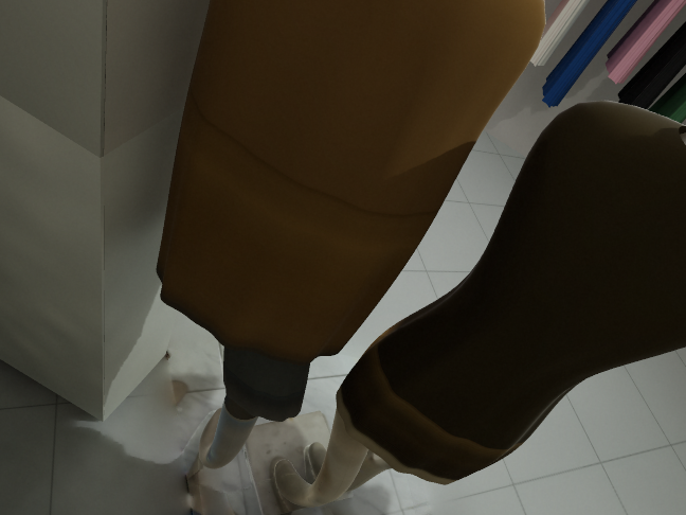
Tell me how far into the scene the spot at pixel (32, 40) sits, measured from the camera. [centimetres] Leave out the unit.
55.4
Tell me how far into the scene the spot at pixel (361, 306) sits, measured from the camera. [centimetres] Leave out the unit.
75.9
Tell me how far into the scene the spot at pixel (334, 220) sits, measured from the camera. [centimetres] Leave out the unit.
59.8
